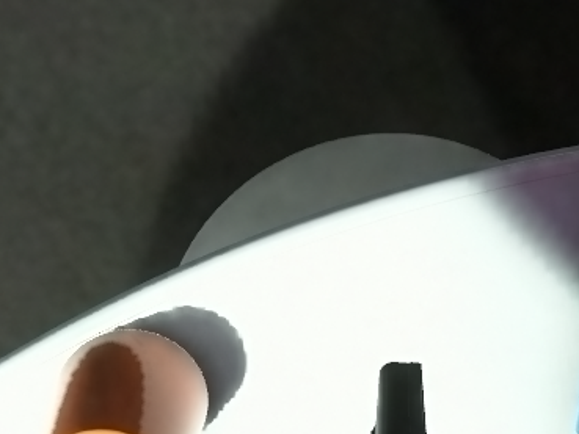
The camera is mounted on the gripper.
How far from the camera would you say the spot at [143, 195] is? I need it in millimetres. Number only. 1369
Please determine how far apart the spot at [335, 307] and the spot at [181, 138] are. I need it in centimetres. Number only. 108.5
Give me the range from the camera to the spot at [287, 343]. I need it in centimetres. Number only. 28.7
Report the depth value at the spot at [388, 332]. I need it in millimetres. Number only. 286
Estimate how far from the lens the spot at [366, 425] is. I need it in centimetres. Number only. 29.3
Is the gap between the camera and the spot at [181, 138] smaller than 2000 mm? Yes.
